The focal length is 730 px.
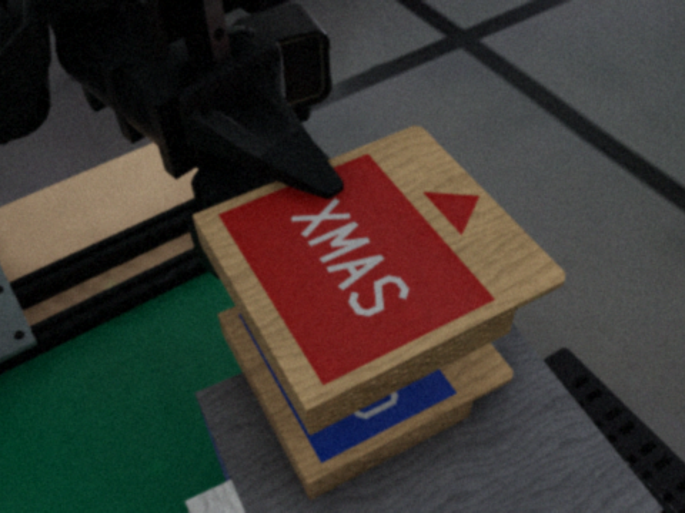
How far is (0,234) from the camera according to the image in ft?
2.207

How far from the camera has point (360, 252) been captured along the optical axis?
0.991 ft

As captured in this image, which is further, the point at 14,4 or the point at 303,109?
the point at 303,109

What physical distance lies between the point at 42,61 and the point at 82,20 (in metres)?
0.039

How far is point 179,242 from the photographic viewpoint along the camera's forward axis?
0.661 metres

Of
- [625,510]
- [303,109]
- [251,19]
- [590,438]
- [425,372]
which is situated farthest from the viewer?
[303,109]

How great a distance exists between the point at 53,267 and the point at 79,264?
0.071 feet

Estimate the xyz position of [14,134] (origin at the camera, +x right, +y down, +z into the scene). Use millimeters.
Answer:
(-180, -67, 398)

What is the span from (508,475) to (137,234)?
1.334 ft

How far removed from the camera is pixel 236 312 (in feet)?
1.303

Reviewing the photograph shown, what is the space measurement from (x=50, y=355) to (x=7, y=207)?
0.635ft

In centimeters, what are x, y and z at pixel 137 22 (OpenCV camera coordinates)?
(-8.5, -9.7, 30.0)

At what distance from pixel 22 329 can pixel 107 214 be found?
155 millimetres

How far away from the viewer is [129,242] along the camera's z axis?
0.634m

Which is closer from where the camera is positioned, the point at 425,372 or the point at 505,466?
the point at 425,372

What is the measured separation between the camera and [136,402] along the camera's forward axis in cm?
55.0

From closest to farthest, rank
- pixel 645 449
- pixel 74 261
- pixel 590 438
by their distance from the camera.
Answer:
pixel 590 438
pixel 645 449
pixel 74 261

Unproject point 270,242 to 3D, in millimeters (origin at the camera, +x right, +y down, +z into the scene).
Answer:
(-30, -6, 307)

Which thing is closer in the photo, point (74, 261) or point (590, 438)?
point (590, 438)

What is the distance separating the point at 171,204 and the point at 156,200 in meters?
0.017

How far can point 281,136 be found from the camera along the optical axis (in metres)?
0.330

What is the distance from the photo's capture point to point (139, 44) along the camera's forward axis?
31.3 cm

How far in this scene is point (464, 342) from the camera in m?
0.283
